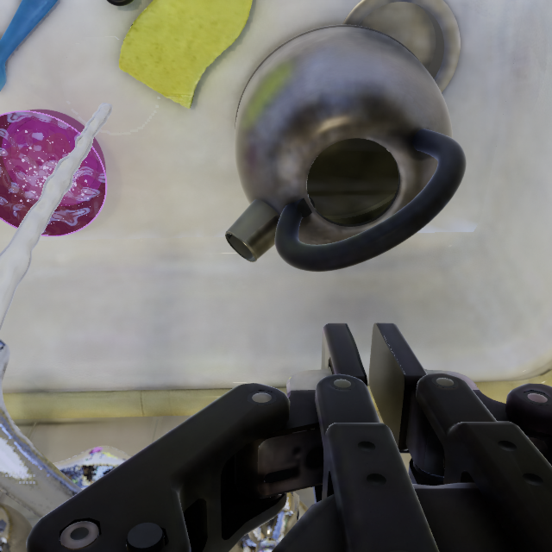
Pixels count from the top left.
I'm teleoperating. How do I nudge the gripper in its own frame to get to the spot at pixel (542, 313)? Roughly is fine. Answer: Right by 22 centimeters, down by 11 centimeters, forward by 30 centimeters
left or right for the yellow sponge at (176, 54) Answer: Left
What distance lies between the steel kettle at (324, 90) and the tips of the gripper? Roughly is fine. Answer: ~28 centimeters
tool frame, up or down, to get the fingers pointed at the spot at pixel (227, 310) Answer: Down
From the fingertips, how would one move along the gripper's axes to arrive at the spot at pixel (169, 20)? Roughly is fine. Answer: Left by 10 centimeters, up by 14 centimeters, forward by 35 centimeters
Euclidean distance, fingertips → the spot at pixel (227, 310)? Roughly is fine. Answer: ~40 centimeters
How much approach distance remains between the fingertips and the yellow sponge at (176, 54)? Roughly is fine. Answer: ~36 centimeters
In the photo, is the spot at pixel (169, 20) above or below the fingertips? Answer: Above
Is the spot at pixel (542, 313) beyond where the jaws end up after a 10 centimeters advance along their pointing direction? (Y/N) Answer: Y
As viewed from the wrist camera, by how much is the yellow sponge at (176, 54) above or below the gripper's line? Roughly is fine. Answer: Up by 11 centimeters
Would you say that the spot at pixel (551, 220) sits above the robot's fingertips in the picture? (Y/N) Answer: Y
